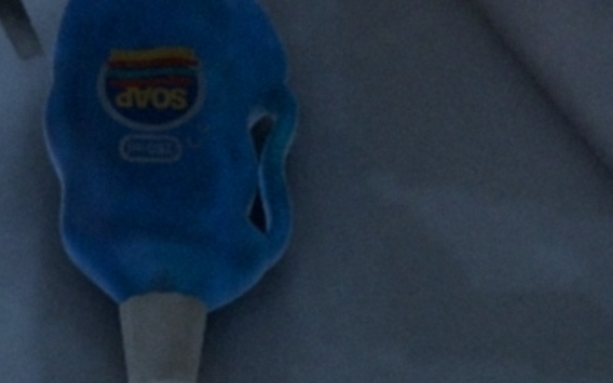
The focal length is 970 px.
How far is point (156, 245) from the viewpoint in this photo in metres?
0.249

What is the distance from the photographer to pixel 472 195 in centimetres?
30.6

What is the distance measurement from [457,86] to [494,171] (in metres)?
0.034

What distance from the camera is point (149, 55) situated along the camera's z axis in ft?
0.887

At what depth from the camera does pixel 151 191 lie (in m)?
0.252

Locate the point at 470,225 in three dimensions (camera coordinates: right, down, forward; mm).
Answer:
(52, 11, 301)

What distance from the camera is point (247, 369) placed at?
0.272 metres

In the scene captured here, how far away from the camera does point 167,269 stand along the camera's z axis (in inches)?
9.78

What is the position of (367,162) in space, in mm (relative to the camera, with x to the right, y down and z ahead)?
(19, -9, 307)

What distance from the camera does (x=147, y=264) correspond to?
9.77 inches

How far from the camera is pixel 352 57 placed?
0.324 meters

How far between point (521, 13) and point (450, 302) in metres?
0.104

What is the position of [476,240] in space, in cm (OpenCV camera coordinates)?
(5.3, 1.5, 29.9)

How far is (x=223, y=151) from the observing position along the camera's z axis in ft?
0.857
